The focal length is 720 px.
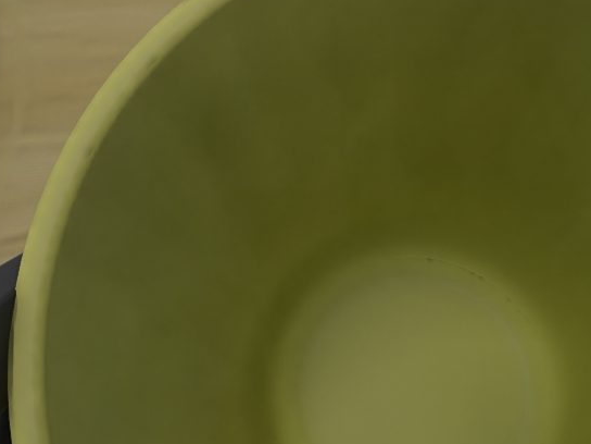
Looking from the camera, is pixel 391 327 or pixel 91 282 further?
pixel 391 327

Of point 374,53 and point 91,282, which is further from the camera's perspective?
point 374,53

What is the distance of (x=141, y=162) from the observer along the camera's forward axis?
0.257 feet

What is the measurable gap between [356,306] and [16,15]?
186 mm

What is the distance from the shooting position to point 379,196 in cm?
14.0

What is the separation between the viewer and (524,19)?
3.46 inches

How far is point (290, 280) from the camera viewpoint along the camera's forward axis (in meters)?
0.151

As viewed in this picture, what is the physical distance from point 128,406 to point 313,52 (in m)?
0.048

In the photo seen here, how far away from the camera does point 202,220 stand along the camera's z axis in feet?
0.330

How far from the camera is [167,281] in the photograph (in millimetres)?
96

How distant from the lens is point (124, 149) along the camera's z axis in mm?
74

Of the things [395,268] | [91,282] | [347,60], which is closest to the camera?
[91,282]

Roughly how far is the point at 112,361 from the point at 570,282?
9.5 centimetres

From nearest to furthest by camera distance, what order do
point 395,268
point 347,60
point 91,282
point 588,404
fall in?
point 91,282, point 347,60, point 588,404, point 395,268

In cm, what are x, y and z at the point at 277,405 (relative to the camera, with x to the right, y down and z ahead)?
(-0.4, 3.9, 15.3)

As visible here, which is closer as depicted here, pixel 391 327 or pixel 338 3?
pixel 338 3

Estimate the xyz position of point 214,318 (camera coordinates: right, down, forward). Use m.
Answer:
(-0.013, 0.016, 0.119)

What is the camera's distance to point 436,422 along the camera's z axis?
0.499 feet

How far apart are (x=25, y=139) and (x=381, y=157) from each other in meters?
0.168

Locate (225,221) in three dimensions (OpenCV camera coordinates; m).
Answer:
(-0.010, 0.000, 0.108)

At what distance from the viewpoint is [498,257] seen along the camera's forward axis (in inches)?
6.02

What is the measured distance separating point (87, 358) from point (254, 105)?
3.8 cm

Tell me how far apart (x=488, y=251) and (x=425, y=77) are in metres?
0.062
